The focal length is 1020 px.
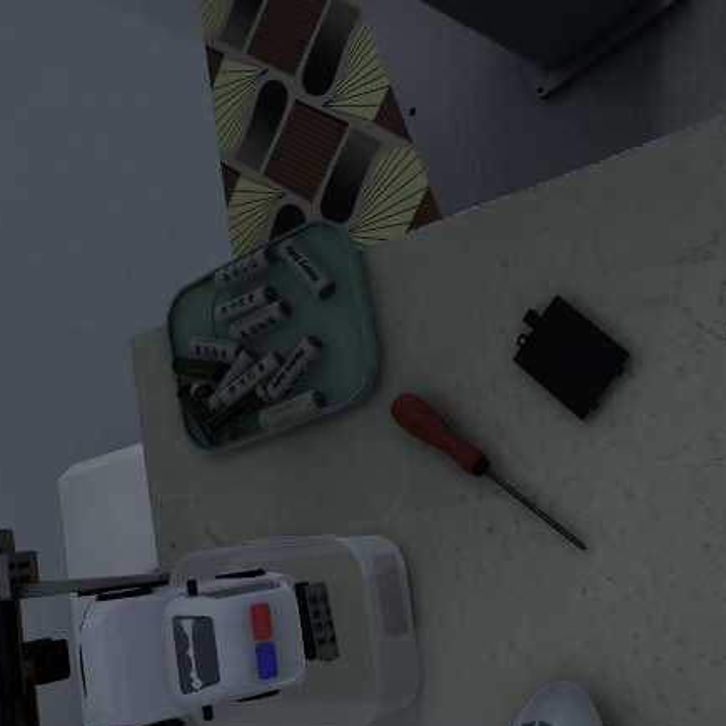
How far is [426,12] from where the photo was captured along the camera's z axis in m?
1.211

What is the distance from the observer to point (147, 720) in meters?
0.539

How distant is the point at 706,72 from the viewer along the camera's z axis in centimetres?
99.2

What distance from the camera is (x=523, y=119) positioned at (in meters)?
1.121

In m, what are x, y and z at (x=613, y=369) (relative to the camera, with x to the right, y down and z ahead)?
(0.131, 0.003, 0.530)

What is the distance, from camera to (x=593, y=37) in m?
1.052

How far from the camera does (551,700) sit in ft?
1.648

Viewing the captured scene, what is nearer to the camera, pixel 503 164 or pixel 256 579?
pixel 256 579

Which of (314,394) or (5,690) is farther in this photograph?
(314,394)

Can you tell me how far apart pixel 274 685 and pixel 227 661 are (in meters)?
0.037

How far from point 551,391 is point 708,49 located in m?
0.590

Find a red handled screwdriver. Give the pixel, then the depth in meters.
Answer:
(459, 449), 0.577 meters

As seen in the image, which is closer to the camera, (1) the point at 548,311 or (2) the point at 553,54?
(1) the point at 548,311

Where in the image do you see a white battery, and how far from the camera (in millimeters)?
[302,352], 654 millimeters

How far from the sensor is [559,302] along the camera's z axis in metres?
0.550

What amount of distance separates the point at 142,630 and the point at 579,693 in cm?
23.5

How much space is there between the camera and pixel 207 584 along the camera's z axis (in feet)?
1.930

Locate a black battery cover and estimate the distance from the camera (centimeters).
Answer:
[588,364], 53.9 centimeters

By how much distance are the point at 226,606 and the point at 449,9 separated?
60.8 centimetres

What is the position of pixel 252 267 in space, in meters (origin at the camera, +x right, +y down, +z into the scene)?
(-0.073, -0.063, 0.686)
